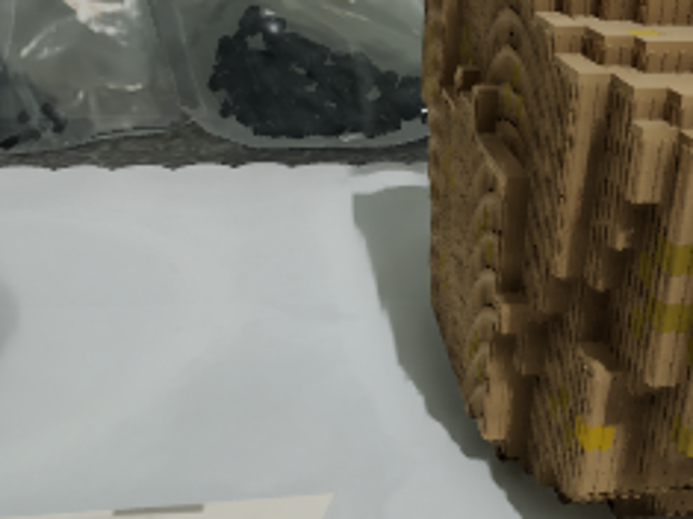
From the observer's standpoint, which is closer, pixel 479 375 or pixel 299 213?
pixel 479 375

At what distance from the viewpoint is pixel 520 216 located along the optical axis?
20.7cm

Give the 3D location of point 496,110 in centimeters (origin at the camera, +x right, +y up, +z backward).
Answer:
(4.1, 4.1, -23.6)

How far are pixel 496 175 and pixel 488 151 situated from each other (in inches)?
0.52

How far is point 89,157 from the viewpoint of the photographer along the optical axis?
50.3 cm

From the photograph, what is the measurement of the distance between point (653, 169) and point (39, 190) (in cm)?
36.4

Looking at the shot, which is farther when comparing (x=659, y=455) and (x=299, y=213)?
(x=299, y=213)

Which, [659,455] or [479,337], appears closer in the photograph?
[659,455]

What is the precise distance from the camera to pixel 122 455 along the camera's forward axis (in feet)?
0.82

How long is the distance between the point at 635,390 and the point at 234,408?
13.4cm

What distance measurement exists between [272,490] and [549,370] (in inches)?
3.21

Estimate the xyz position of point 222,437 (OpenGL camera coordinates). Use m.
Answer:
(-0.036, -0.053, -0.257)

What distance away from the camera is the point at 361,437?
0.26 metres

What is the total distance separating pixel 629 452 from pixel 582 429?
0.040ft

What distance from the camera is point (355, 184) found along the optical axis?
0.46 meters

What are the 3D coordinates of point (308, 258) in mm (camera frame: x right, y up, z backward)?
(-16, 1, -375)

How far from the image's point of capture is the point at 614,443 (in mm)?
190

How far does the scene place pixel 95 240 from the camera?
1.284 ft

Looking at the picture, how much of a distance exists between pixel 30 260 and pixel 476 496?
227mm

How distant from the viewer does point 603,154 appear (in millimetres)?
173

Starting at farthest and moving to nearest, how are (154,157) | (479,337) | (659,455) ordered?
(154,157) > (479,337) > (659,455)

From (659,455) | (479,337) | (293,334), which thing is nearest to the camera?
(659,455)

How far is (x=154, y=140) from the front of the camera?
53.6 cm
